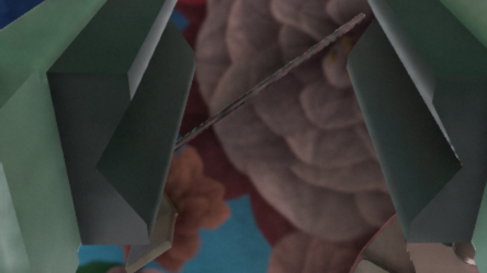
- From the fingertips, how far forward (along the gripper axis) is the thin metal rod (mm)? Number only.
= 49
- Along the approach direction, how far must the gripper still advance to reach the spot at pixel (238, 16) (mm)? Number only.
= 59
- How far forward, along the gripper's axis, is the spot at pixel (314, 216) from the tips of the jaws (mm)? Number only.
= 26
- Tell me whether the thin metal rod is left or right of the end effector.
= right
- What left-right shift would put the TCP in line with the spot at pixel (238, 16) (mm)? Number only. Positive means left.
= 9
- Report the distance the spot at pixel (215, 263) lies ahead of the fingertips along the gripper's heading. Use mm. Number only.
= 23
- Left of the end effector or right of it, where's the spot at pixel (314, 216)?
= right
